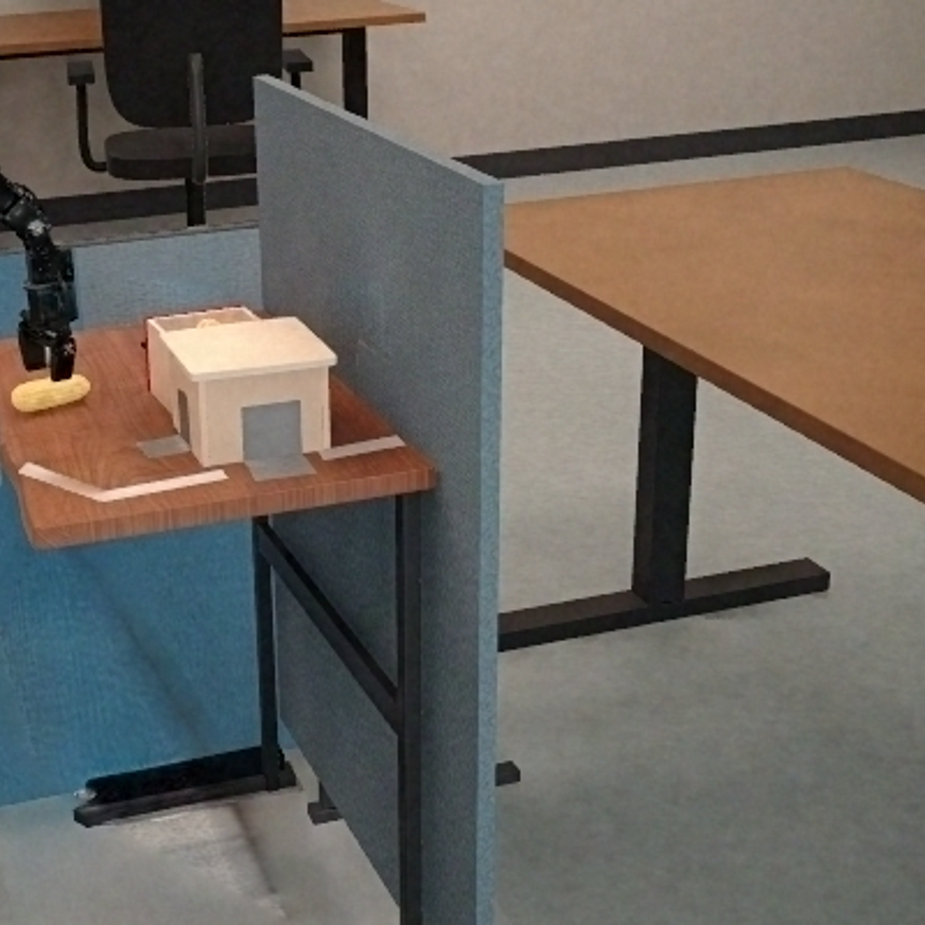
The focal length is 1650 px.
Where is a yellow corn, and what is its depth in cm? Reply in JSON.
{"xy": [28, 401], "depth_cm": 180.7}
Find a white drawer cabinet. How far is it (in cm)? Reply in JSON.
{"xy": [213, 373], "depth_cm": 161.1}
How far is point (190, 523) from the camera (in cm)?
157.2
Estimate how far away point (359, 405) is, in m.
1.805
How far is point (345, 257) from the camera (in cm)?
182.0
